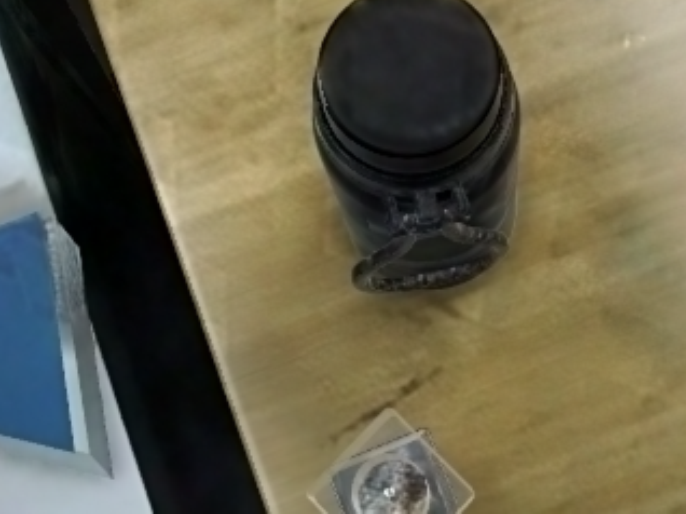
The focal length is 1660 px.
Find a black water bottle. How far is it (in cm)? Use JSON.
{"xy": [432, 249], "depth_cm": 70.8}
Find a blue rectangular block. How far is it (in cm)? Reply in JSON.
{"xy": [44, 400], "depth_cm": 80.5}
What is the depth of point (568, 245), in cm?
80.8
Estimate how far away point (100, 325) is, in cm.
90.7
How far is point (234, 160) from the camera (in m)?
0.830
